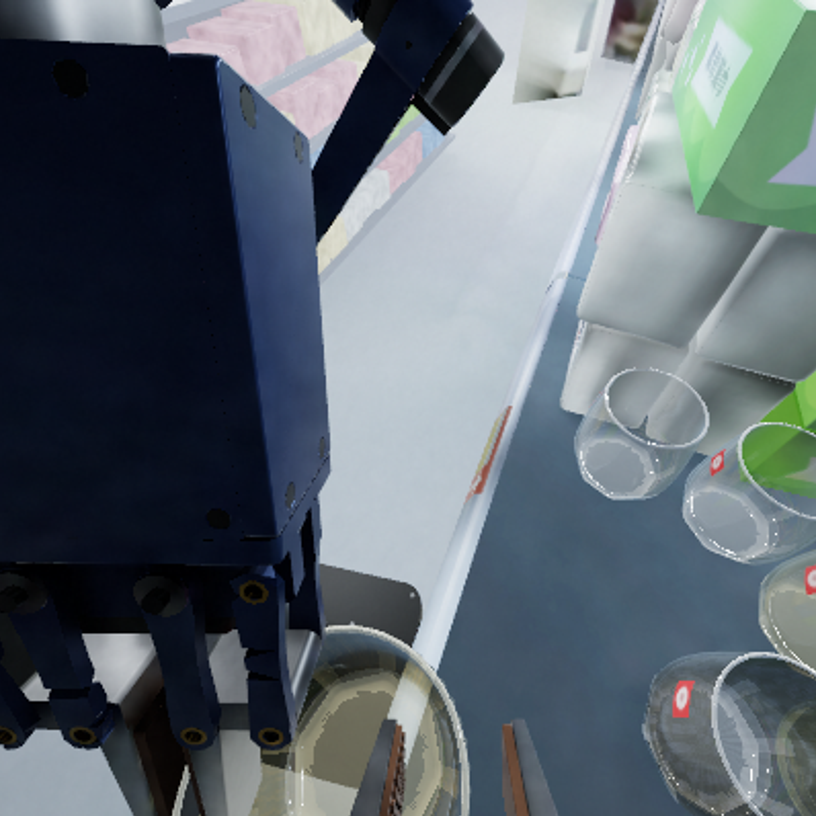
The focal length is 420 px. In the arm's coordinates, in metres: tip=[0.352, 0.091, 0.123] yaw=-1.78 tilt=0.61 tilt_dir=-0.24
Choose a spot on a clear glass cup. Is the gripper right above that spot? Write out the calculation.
Clear glass cup: pixel (614, 452)
Where the gripper would land: (450, 746)
Error right in the picture ≈ 0.119 m
Error up in the picture ≈ 0.169 m
Picture right, in the arm's axes = (cos(yaw), sin(yaw)) = (cos(-1.78), sin(-1.78)) = (-0.208, -0.978)
Picture up, in the arm's axes = (-sin(yaw), cos(yaw)) = (0.978, -0.208)
Move = error right · picture right + error up · picture up = 0.119 · (-0.208, -0.978) + 0.169 · (0.978, -0.208) = (0.141, -0.152) m
Target = tip + move = (0.352, 0.091) + (0.141, -0.152) = (0.493, -0.061) m
Distance to move = √(0.141² + (-0.152)²) = 0.207 m
Lined up (within 0.02 m)? 0.207 ≥ 0.02, so no
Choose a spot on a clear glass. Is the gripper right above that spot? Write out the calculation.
Clear glass: pixel (786, 497)
Where the gripper would land: (450, 746)
Error right in the picture ≈ 0.269 m
Error up in the picture ≈ 0.155 m
Picture right, in the arm's axes = (cos(yaw), sin(yaw)) = (cos(-1.78), sin(-1.78)) = (-0.208, -0.978)
Picture up, in the arm's axes = (-sin(yaw), cos(yaw)) = (0.978, -0.208)
Move = error right · picture right + error up · picture up = 0.269 · (-0.208, -0.978) + 0.155 · (0.978, -0.208) = (0.096, -0.295) m
Target = tip + move = (0.352, 0.091) + (0.096, -0.295) = (0.448, -0.204) m
Distance to move = √(0.096² + (-0.295)²) = 0.310 m
Lined up (within 0.02 m)? 0.310 ≥ 0.02, so no
